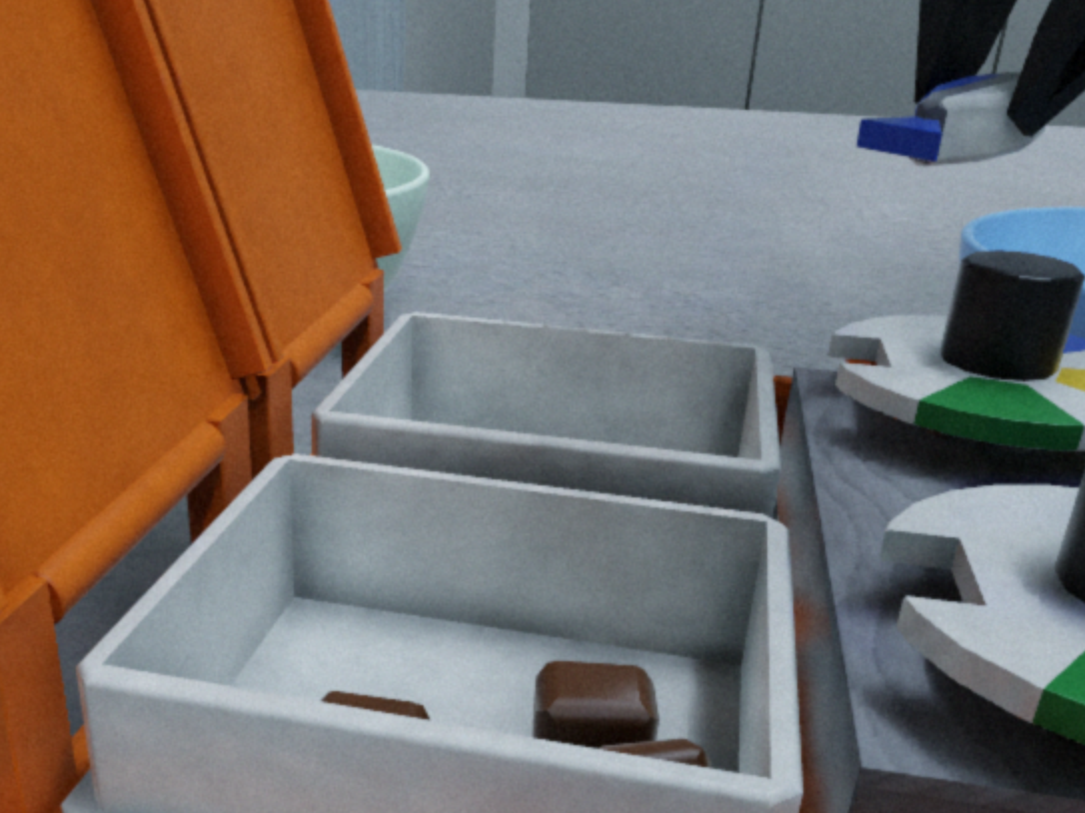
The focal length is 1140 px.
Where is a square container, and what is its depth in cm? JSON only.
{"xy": [470, 578], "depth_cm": 16.6}
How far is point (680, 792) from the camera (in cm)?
10.4
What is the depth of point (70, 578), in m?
0.122
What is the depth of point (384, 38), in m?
1.485
